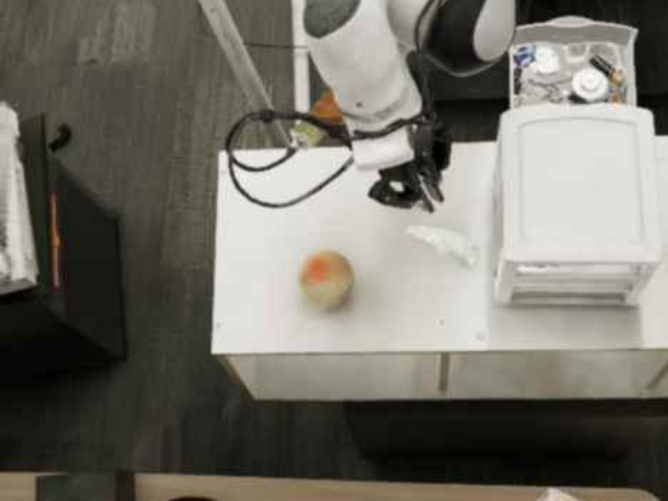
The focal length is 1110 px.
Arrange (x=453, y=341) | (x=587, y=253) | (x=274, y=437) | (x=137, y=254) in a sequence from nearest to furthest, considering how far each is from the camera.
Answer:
(x=587, y=253), (x=453, y=341), (x=274, y=437), (x=137, y=254)

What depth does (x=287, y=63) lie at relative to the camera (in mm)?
2496

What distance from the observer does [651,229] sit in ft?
4.24

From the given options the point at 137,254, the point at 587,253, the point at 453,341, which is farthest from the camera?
the point at 137,254

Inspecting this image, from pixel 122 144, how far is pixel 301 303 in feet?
3.67

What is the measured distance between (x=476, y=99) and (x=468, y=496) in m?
1.12

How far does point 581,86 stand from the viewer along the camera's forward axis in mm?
1411

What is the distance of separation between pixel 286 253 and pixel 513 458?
2.829 ft

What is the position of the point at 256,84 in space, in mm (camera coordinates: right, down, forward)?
(-132, -282, 1873)

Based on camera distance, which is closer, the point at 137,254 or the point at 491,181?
the point at 491,181

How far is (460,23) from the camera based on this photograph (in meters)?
1.10

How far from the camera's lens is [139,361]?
2293mm

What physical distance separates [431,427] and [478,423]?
8.5 cm

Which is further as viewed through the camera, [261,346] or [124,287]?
[124,287]

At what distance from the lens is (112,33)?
2.56 meters

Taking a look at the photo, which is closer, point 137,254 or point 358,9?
point 358,9

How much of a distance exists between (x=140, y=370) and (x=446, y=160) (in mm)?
1135

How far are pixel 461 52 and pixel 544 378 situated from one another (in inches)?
29.60

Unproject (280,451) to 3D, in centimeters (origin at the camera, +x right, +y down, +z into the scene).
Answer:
(-10.7, 40.1, 220.9)

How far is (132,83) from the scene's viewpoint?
251.2 cm

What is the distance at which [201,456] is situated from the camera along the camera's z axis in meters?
2.22

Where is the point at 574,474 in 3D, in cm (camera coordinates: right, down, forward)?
(46.0, 42.9, 215.1)

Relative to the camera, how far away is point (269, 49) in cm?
251.2
